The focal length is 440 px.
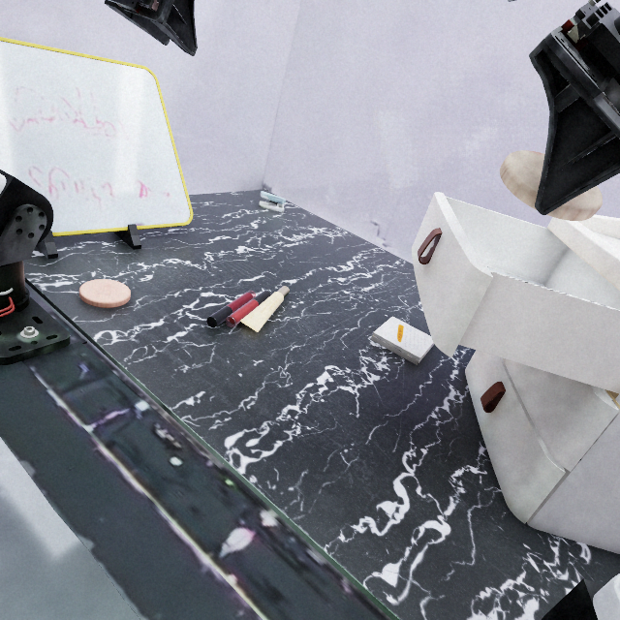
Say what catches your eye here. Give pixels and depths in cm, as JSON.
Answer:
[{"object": "orange red lip gloss tube", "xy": [247, 309], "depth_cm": 61.2}, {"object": "white square block", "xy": [411, 342], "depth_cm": 66.0}]

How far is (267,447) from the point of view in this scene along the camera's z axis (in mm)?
432

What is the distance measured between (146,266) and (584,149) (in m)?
0.565

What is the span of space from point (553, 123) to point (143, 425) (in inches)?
16.49

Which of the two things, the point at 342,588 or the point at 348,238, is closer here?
the point at 342,588

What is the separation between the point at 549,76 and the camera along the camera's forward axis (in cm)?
30.0

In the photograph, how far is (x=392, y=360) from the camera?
62.8 cm

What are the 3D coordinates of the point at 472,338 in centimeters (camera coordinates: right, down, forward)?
(13.5, 2.4, 37.1)

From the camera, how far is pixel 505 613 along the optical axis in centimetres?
35.2

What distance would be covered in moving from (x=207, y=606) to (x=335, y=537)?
114mm

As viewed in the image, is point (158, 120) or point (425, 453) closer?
point (425, 453)

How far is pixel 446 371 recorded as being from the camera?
25.30 inches

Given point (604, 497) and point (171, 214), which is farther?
point (171, 214)

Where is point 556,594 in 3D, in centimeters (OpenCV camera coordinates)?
(21.0, 24.3, 38.0)

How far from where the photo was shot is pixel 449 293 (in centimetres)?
36.7

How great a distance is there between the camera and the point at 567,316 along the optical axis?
0.348m

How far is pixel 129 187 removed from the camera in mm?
715

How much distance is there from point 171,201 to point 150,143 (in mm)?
99
